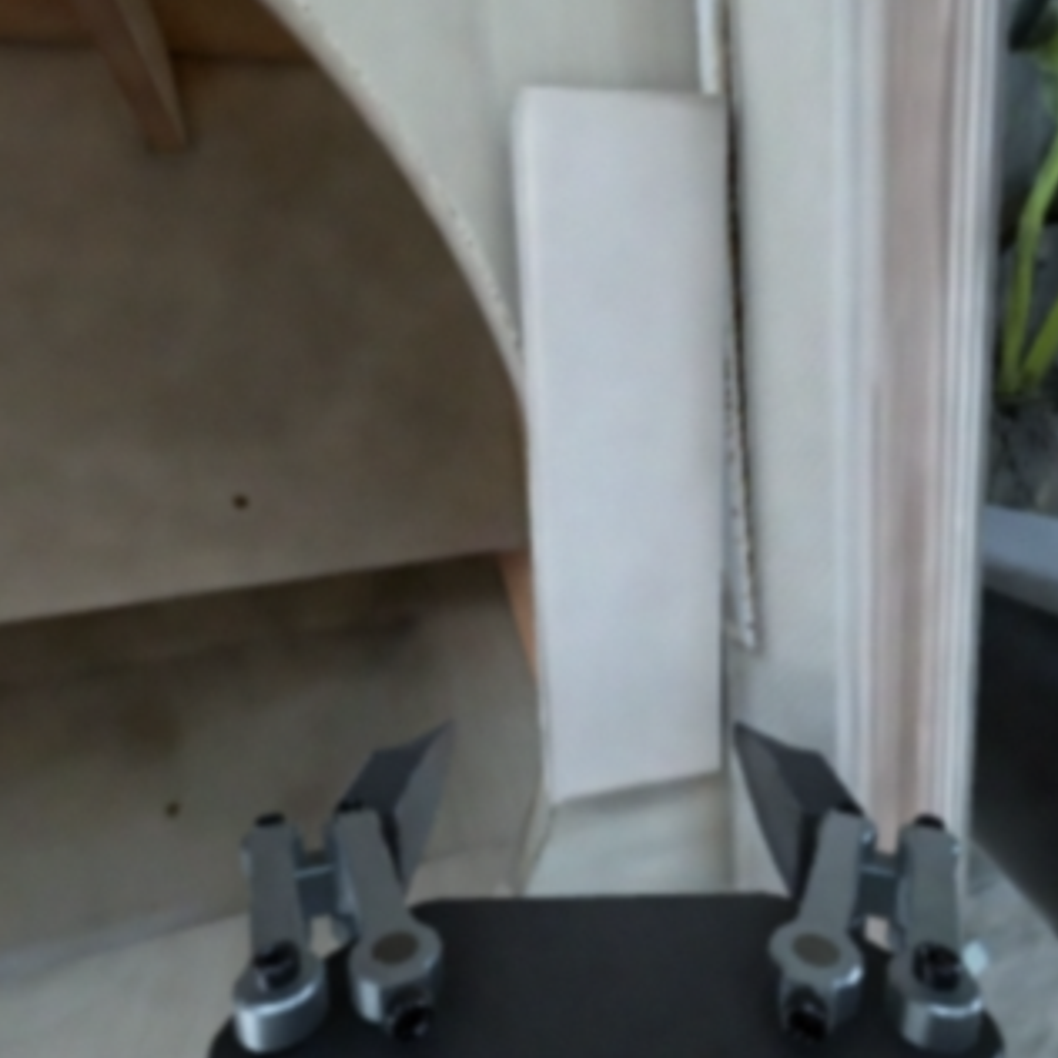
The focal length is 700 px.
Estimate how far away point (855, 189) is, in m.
0.147
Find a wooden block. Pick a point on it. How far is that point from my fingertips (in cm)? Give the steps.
Where the fingertips would meet: at (594, 728), depth ≈ 19.8 cm
Wooden block: at (644, 657), depth ≈ 19.2 cm
Forward = object depth − fingertip depth = 19.2 − 19.8 = -0.6 cm
Right of the fingertips ≈ 1.4 cm
Down from the fingertips ≈ -1.9 cm
Straight-line distance = √(forward² + right² + down²) = √((-0.6)² + 1.4² + (-1.9)²) = 2.4 cm
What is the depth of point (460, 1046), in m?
0.080
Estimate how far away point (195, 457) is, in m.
0.420
